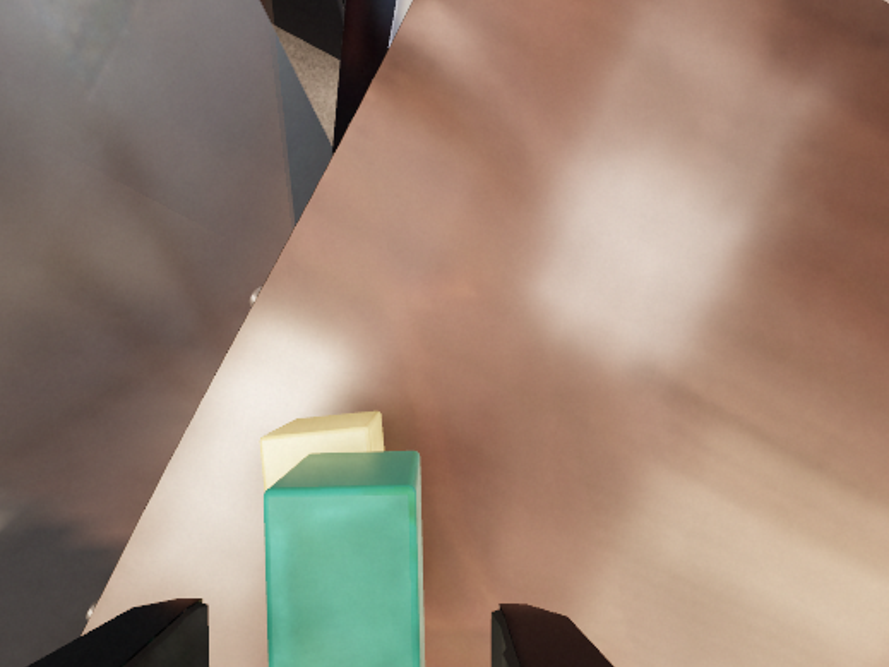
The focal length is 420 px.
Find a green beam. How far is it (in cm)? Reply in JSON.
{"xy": [321, 588], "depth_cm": 7.9}
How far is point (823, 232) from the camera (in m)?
0.136
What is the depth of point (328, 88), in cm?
84.7
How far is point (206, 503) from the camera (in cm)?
13.6
